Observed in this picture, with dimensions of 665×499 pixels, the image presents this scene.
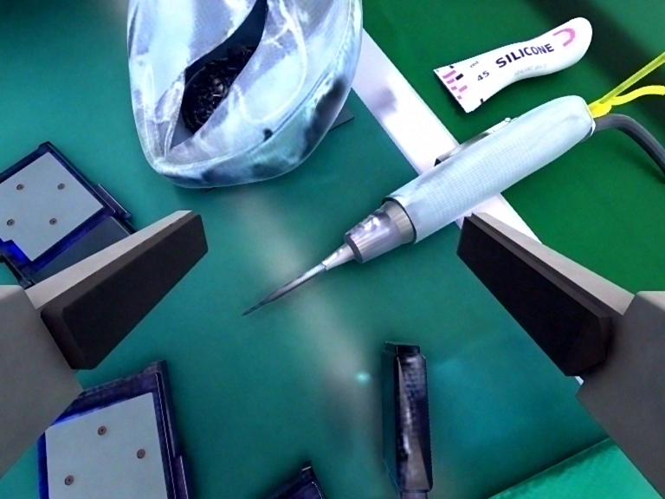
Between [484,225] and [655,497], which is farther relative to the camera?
[655,497]

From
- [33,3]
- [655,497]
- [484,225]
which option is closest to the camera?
[484,225]

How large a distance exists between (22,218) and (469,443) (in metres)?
0.295

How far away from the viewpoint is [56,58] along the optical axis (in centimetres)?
20.6

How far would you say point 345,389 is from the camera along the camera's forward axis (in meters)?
0.160

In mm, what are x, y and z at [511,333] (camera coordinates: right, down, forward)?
(117, 55, 176)

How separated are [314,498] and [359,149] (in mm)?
215

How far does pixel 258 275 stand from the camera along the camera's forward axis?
17.4 centimetres

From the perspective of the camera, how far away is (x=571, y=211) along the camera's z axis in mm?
213

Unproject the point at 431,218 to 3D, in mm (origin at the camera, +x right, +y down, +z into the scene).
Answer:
(59, -18, 159)

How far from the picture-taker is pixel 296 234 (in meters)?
0.183

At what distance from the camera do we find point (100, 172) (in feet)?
0.605

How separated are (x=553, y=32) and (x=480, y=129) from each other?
0.344 feet

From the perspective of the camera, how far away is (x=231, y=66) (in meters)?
0.186

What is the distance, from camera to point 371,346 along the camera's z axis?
167mm

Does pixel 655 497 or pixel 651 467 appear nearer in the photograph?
pixel 651 467

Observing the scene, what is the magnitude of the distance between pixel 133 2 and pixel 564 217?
0.326 metres
